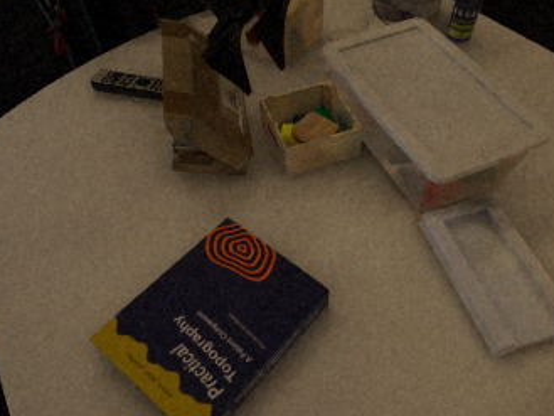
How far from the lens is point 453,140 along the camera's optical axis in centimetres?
68.4

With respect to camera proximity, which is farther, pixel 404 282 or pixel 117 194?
pixel 117 194

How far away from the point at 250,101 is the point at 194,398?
1.848 feet

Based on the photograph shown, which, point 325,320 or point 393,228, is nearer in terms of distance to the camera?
point 325,320

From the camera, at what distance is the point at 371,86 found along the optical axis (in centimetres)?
76.2

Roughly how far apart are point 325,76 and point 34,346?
68.4 centimetres

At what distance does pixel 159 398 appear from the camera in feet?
1.789

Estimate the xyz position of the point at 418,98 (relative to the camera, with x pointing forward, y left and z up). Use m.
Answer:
(0.741, -0.213, 0.164)

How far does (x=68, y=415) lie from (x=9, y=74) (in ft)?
6.891

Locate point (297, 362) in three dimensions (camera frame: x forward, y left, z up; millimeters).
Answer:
(612, -26, -196)

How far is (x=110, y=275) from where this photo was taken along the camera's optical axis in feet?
2.303

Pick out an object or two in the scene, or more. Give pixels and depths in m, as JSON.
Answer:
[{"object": "cardboard box", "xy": [196, 98], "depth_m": 0.748}, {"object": "blue book", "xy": [191, 310], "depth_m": 0.610}, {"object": "small wooden box", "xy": [351, 135], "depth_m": 0.785}, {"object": "black remote control", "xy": [149, 86], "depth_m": 0.924}, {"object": "white tray", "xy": [492, 248], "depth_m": 0.690}]

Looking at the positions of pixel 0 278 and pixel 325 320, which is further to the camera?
pixel 0 278

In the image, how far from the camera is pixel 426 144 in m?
0.681

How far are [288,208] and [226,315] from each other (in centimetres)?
22.5

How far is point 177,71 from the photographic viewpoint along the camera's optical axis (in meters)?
0.768

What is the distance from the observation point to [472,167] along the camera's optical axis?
0.644 meters

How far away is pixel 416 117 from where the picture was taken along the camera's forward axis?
0.716m
